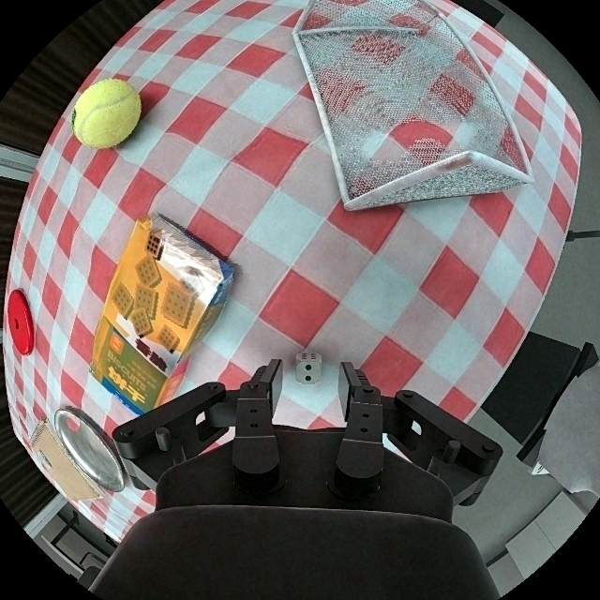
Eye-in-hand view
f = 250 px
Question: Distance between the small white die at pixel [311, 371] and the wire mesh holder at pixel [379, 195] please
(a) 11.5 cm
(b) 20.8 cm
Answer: a

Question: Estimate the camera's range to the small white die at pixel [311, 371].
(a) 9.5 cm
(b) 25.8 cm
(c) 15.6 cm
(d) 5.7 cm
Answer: c

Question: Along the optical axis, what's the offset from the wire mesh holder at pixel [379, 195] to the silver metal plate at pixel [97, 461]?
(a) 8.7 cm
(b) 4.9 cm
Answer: a

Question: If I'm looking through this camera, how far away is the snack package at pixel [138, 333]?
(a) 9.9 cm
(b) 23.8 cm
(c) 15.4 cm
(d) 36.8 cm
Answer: c

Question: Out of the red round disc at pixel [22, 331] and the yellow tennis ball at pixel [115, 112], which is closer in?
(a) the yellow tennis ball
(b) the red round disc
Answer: a

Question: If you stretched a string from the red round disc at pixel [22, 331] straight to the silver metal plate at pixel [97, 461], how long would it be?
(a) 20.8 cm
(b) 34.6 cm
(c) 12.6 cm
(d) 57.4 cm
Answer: a

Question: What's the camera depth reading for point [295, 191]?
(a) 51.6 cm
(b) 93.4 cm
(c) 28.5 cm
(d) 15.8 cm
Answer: d

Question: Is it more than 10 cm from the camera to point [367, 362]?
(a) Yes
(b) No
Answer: a

